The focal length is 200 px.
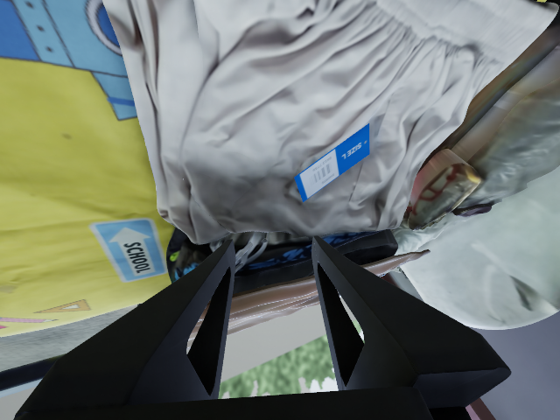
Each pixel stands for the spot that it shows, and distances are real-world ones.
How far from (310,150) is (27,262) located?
1.104ft

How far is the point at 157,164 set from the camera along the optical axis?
0.18m

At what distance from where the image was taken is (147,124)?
15.7cm

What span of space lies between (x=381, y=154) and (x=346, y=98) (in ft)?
0.37

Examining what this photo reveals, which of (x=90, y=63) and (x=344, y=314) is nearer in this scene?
(x=344, y=314)

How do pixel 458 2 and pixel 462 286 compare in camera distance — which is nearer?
pixel 458 2

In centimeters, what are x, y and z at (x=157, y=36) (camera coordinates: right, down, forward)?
(-6.6, -9.4, 11.0)

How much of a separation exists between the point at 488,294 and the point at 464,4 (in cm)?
42.2

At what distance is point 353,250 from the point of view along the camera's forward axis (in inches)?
11.85

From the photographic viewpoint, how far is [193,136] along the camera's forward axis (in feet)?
0.55

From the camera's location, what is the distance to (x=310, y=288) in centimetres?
25.0

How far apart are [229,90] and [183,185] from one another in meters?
0.10

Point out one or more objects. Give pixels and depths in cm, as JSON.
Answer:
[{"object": "beige shorts", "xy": [172, 66], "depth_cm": 12.0}]

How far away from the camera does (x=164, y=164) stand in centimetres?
18.6

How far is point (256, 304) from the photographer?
22.0 centimetres

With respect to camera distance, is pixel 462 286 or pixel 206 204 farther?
pixel 462 286

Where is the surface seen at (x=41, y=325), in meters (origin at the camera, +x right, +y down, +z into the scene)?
(-0.374, 0.182, 0.318)

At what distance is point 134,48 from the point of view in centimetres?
12.1
